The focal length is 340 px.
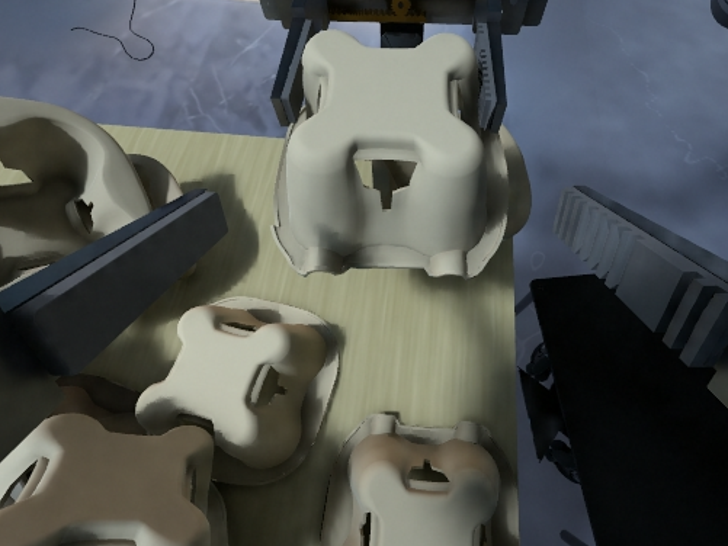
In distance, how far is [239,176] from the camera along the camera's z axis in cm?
29.8

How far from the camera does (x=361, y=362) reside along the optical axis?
226 mm

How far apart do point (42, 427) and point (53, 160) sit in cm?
16.9

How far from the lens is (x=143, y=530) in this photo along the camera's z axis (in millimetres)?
120

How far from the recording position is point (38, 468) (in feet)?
0.431

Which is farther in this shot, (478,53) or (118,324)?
(478,53)

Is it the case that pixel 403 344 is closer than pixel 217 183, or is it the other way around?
pixel 403 344

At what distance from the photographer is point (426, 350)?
0.223 metres

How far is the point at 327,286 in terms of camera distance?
0.250 meters

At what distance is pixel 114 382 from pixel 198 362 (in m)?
0.091

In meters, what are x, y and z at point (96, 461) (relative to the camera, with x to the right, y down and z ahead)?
(-0.096, 0.069, 0.136)

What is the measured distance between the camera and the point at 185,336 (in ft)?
0.638

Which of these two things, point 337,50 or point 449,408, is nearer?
point 337,50

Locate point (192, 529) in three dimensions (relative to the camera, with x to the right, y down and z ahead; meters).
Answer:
(-0.058, 0.090, 0.126)

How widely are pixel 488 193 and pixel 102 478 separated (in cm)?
18.5

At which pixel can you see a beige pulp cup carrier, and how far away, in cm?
[417, 516], 15.0 cm

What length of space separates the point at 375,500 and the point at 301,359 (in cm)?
8.2

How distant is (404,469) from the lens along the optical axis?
16.5cm
